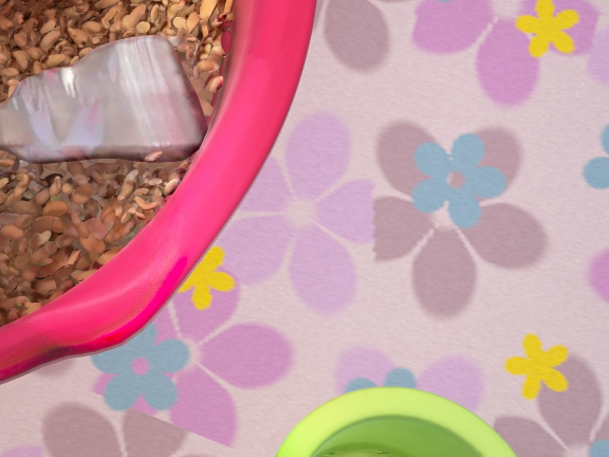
> Is the separation between the surface at (49,309) and the camera under 100 cm?
yes
> How far is it from the surface at (49,309) over to the surface at (45,0)?
20.3 cm
> Measure the surface at (455,415) to the surface at (136,171), straight line.
19.6 cm
